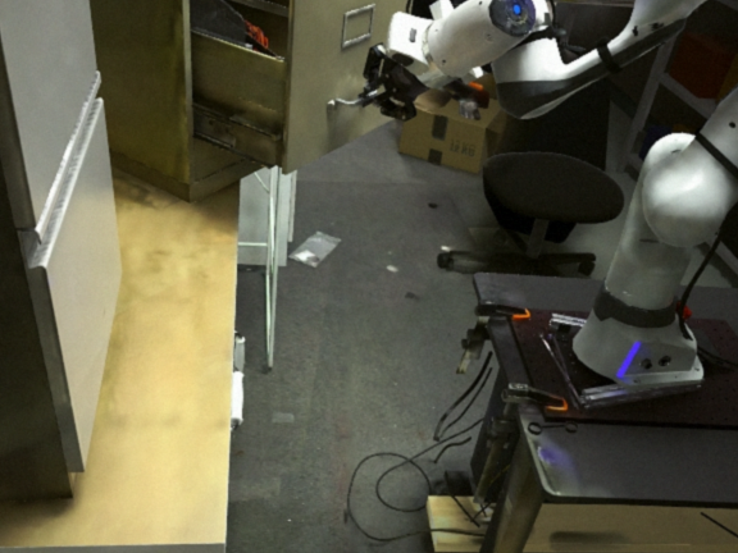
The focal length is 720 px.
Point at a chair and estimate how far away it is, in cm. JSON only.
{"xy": [537, 193], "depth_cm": 241.7}
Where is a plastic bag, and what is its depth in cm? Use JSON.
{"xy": [310, 255], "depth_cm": 284.4}
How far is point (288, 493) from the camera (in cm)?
191.8
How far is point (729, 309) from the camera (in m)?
1.515
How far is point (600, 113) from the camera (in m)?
2.666
